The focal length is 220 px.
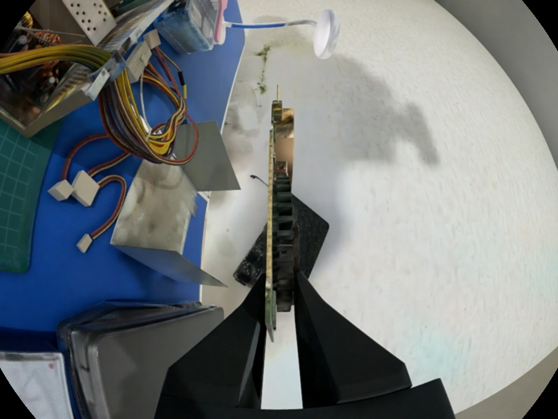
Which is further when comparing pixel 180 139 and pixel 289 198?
pixel 180 139

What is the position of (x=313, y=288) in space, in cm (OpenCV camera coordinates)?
(1.4, 3.2, 8.6)

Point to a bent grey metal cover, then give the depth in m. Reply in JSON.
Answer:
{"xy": [173, 195], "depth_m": 0.270}

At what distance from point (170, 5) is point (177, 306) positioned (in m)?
0.368

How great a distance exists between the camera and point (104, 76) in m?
0.062

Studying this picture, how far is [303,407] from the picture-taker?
0.069 meters

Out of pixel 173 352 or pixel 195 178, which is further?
pixel 195 178

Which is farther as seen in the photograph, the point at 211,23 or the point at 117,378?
the point at 211,23

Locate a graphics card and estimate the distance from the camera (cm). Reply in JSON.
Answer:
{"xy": [284, 247], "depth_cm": 8.8}

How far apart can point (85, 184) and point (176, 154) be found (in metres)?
0.155

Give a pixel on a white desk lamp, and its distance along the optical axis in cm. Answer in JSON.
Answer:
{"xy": [327, 31], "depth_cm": 28.1}

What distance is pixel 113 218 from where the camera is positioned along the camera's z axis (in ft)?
0.509

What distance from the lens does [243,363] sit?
4.5 centimetres

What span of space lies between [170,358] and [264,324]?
0.456ft

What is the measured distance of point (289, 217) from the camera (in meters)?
0.092

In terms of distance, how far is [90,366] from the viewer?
7.5cm

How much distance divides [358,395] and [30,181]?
18.7 cm

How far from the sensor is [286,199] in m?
0.101

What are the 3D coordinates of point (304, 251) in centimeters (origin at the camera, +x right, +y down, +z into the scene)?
(6.3, 10.2, 53.0)

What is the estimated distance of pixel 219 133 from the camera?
0.240 m
